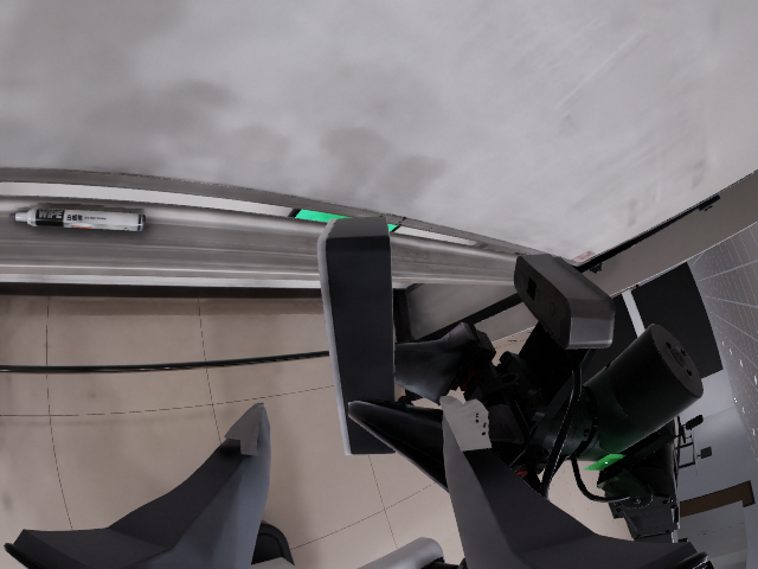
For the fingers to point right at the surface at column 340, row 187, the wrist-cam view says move up.
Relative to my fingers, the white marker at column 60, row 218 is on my left.
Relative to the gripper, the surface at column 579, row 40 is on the right.
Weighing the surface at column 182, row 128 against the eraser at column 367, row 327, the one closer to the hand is the eraser at column 367, row 327.
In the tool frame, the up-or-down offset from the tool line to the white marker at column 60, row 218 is 5.4 cm up.
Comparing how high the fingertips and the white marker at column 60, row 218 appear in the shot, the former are lower.
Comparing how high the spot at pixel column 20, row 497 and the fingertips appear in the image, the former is lower.
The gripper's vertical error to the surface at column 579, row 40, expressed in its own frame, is 18.3 cm up.
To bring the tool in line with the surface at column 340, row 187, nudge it left.
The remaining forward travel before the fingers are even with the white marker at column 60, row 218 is 12.7 cm.
